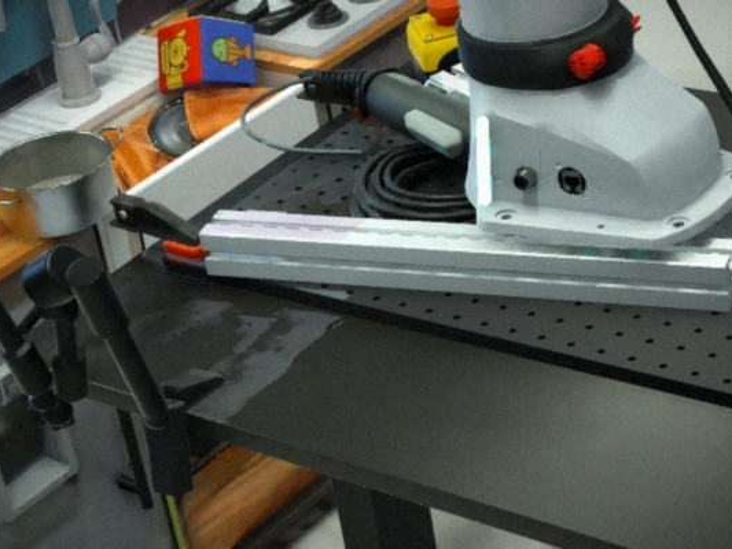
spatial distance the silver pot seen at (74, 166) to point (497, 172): 0.7 m
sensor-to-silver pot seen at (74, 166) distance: 2.2 m
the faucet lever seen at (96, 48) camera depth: 2.4 m
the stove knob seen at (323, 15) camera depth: 2.5 m
